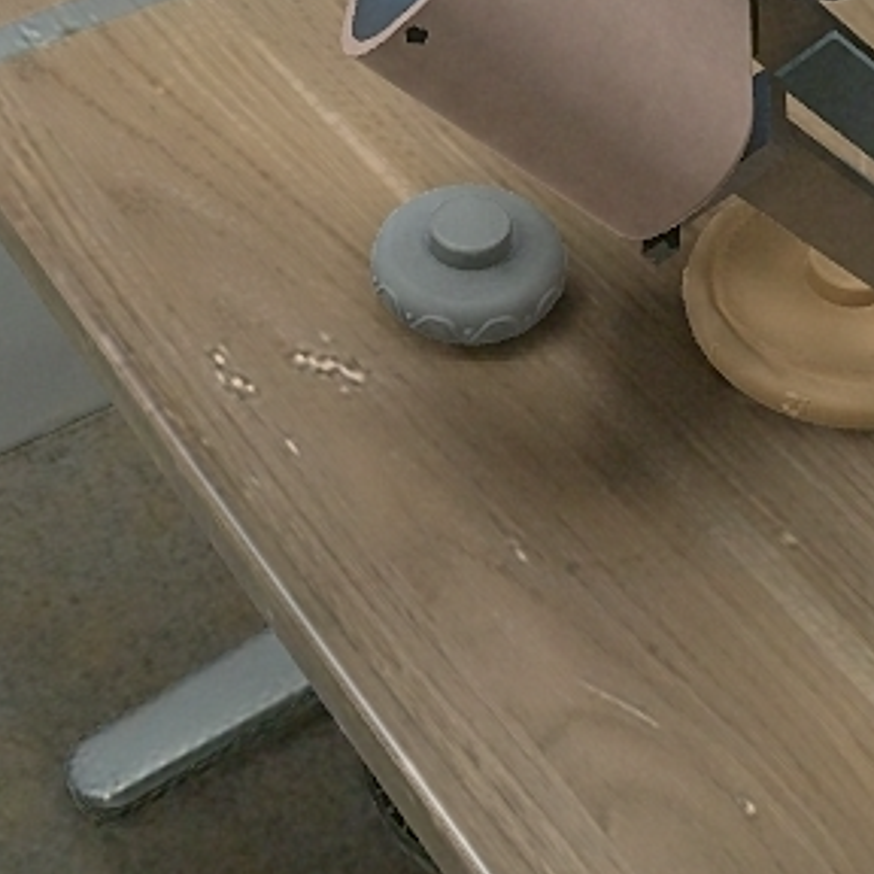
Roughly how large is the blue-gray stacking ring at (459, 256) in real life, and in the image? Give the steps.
Actual size ≈ 5.9 cm
Edges: (370, 264), (567, 264)
Size in pixels = 567 − 370 = 197 px
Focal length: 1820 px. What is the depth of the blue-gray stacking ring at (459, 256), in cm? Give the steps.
Distance = focal length × actual size ÷ size in pixels = 1820 × 5.9 ÷ 197 = 54.5 cm
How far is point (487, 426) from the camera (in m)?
0.521
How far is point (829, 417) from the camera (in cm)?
51.1
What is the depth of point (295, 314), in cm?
55.2
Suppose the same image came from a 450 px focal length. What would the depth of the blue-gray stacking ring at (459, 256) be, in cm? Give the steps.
Distance = focal length × actual size ÷ size in pixels = 450 × 5.9 ÷ 197 = 13.5 cm
